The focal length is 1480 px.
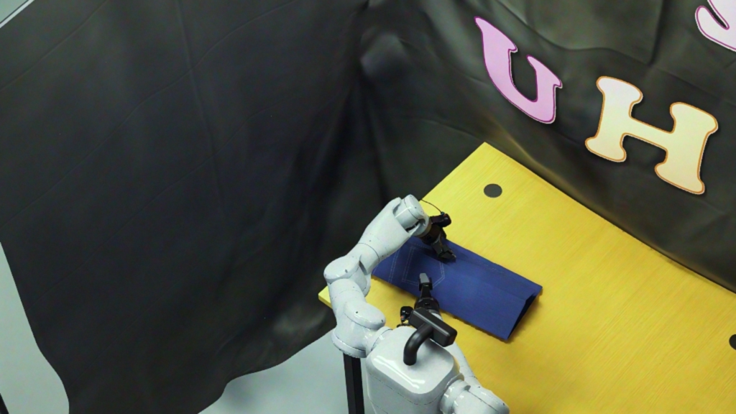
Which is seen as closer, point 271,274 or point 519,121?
point 519,121

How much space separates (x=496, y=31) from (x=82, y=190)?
1254 millimetres

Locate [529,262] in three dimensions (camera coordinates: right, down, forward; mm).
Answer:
(489, 169, 4493)

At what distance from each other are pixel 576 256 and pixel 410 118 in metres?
0.770

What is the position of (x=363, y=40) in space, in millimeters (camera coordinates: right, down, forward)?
(-14, -512, 4566)

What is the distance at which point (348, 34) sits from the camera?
444.3cm

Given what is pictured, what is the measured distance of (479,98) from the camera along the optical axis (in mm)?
4554

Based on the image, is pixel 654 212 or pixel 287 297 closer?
pixel 654 212

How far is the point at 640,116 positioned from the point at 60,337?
173.7 centimetres

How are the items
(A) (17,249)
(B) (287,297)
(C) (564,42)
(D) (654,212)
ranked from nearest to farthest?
1. (A) (17,249)
2. (C) (564,42)
3. (D) (654,212)
4. (B) (287,297)

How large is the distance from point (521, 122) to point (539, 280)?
0.481 m

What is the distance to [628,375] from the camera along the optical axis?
422.5cm

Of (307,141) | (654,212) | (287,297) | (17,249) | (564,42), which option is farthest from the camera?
(287,297)

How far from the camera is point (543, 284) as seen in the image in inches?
174.74

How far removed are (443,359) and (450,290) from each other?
2.380 ft

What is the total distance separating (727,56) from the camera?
3809 millimetres

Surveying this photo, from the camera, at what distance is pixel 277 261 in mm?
4872

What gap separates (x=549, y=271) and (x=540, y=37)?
759 millimetres

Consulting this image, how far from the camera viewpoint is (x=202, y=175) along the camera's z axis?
431.6 centimetres

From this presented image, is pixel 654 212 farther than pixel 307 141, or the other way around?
pixel 307 141

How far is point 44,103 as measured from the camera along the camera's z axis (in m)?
3.597

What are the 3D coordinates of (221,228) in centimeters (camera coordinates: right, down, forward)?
(-44.7, 6.5, 453.0)

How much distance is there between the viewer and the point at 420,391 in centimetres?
362.3
